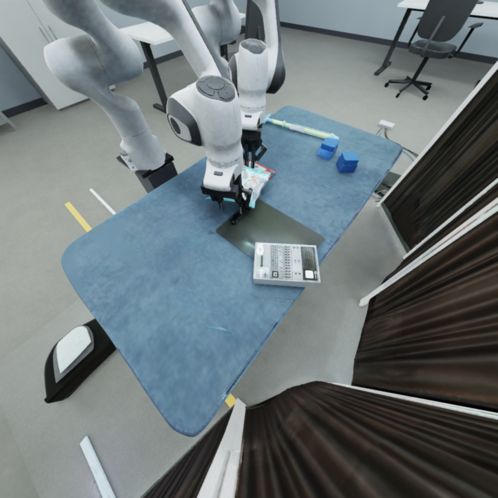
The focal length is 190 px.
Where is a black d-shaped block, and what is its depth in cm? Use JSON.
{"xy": [75, 375], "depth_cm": 96.7}
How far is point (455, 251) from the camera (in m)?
0.533
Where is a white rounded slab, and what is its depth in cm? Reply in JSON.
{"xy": [64, 359], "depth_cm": 95.0}
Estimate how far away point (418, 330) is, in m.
0.567
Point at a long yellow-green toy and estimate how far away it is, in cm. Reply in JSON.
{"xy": [310, 131], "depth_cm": 93.9}
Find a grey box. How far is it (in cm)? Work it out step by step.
Position in the image: (304, 274)
Edge pixels: (253, 263), (318, 266)
Size in the image = sqrt((318 - 253)**2 + (266 - 263)**2) = 65 px
Physical size ~ 18.7 cm
Distance from the camera = focal length * physical size / size in the image = 190 * 18.7 / 65 = 54.7 cm
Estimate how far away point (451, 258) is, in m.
0.541
